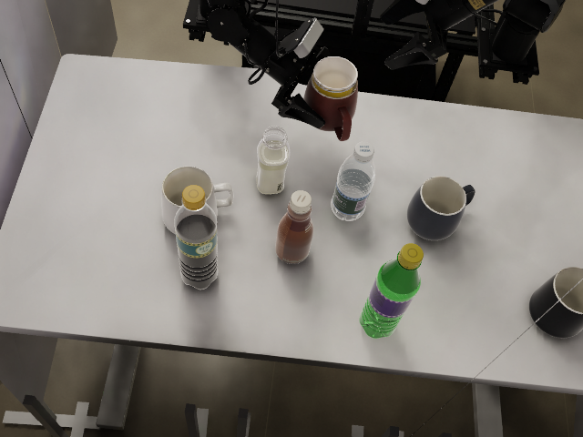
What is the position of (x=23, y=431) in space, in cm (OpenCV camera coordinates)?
(-66.8, 53.0, 164.9)

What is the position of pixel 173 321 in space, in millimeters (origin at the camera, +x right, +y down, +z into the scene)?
(-185, 162, 1039)

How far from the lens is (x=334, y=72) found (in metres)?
1.116

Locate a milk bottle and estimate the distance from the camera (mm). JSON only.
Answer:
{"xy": [278, 163], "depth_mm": 1090}

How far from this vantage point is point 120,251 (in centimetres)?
109.5

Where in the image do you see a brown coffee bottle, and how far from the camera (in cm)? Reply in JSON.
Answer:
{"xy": [300, 218], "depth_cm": 99.5}

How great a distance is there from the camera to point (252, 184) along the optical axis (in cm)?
118.7

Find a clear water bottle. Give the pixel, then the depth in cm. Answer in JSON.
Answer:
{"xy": [346, 207], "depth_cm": 111.9}

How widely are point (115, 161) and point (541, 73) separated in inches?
72.11

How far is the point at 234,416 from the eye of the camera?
171.2cm

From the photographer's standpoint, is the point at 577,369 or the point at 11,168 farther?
the point at 11,168

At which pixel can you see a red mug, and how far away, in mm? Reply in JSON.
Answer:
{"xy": [333, 116], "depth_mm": 1102}

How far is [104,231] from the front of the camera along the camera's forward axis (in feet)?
3.648

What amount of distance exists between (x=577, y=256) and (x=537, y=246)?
7.1 cm

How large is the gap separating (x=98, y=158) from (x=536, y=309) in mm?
793

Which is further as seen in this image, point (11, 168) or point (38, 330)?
point (11, 168)

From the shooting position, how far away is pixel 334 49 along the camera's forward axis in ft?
5.564

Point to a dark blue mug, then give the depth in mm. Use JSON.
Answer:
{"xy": [430, 218], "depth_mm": 1095}

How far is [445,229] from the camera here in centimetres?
111.2

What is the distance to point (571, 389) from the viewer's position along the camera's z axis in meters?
1.040

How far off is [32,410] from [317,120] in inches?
30.78

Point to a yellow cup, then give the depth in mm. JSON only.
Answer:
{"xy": [336, 68], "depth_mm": 1112}

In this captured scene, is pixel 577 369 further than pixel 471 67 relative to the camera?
No
